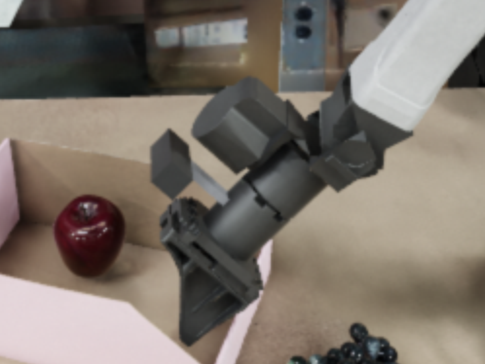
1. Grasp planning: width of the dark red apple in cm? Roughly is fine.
9 cm
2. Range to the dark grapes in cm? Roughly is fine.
88 cm
